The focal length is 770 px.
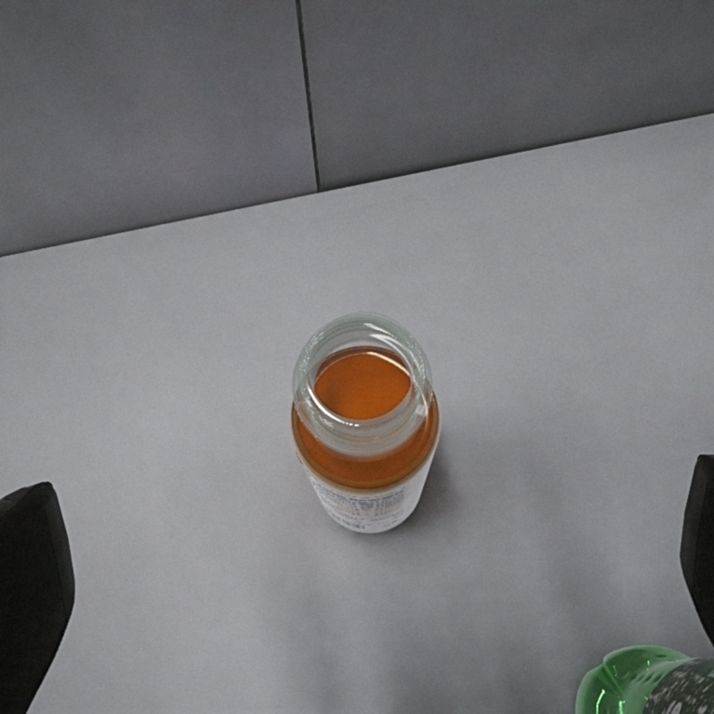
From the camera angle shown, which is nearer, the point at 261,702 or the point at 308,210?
the point at 261,702

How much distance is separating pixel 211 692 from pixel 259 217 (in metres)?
0.249

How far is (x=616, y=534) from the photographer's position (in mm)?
377

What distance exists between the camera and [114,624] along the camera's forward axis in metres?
0.371

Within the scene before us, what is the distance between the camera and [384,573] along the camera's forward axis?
0.375 metres

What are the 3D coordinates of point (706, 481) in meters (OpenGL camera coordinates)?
(0.052, -0.018, -0.114)

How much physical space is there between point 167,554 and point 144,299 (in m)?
0.138

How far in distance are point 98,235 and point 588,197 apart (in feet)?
0.916

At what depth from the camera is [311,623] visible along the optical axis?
368 millimetres

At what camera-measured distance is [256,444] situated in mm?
397

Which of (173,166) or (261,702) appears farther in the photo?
(173,166)

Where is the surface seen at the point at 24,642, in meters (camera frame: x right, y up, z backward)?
(-0.048, -0.041, -0.110)

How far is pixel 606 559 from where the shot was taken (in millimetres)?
374

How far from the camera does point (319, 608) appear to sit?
0.370 metres

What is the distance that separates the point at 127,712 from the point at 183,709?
0.026 meters

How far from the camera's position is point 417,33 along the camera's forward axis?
34.1 cm

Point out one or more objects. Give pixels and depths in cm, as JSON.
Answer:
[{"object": "orange juice bottle", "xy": [380, 449], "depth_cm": 22.0}]

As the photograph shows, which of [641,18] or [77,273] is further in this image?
[77,273]
